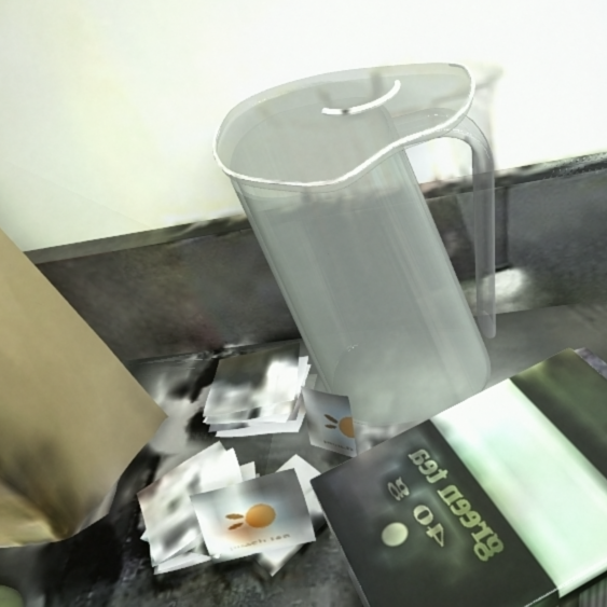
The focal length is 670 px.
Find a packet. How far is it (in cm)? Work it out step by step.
Pixel: (271, 523)
Edges: (201, 531), (306, 503)
Apparent size = sqrt((306 - 201)**2 + (531 - 503)**2) = 109 px
Actual size ~ 5.6 cm
Depth = focal length * actual size / apparent size = 670 * 5.6 / 109 = 34.4 cm
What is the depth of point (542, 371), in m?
0.290
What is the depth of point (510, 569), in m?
0.226
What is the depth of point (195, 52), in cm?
38.2
